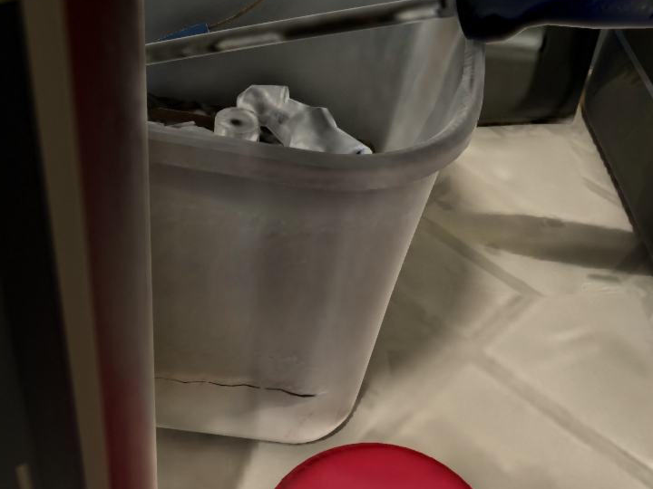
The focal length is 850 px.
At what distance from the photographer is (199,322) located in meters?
0.20

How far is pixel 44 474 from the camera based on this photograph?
0.11 meters

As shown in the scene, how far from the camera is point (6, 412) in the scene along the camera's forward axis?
96mm

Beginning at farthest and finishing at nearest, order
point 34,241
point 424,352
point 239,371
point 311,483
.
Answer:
point 424,352
point 239,371
point 311,483
point 34,241

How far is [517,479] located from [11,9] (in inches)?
8.25

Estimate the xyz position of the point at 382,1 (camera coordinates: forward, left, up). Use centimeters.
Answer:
(27.5, -1.8, 7.9)

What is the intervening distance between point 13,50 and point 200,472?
0.18 metres

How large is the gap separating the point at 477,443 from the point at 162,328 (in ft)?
0.34

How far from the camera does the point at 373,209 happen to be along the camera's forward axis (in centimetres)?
16.7

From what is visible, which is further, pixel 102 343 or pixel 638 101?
pixel 638 101

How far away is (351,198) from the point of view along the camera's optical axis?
0.532 ft

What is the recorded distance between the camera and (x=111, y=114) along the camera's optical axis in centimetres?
8.5

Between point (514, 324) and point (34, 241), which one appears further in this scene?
point (514, 324)

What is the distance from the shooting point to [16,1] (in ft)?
0.22

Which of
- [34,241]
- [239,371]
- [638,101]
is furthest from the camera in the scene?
[638,101]

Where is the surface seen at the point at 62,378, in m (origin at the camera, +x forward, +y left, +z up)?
(0.099, 0.030, -0.015)

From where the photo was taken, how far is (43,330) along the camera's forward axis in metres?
0.09

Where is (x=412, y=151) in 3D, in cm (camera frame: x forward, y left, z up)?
(15.6, -1.6, 1.7)

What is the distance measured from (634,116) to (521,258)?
0.08 m

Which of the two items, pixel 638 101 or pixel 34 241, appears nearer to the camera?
pixel 34 241

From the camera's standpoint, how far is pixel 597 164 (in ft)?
1.20

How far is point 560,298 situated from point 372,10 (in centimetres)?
14.3

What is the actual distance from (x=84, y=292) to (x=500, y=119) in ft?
1.00
